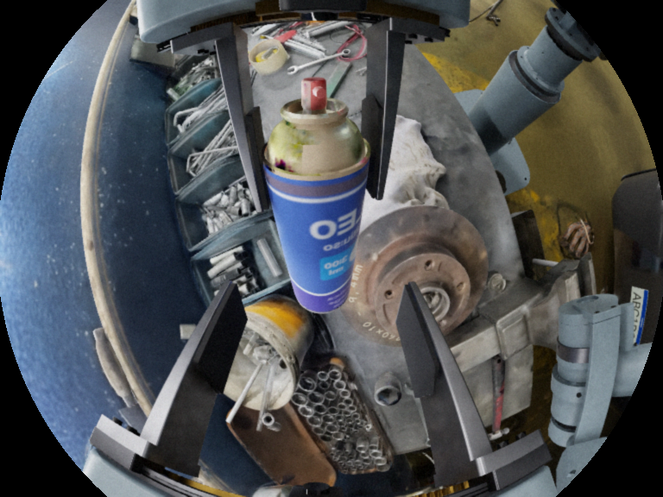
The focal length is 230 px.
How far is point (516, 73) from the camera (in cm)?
29.2
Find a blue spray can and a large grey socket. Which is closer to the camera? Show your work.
Blue spray can: at (318, 198), depth: about 10.3 cm
Large grey socket: at (386, 397), depth: about 38.9 cm
Comparison: 10.3 < 38.9
Closer to the camera: blue spray can
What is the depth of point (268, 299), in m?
0.425
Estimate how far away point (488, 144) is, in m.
0.582
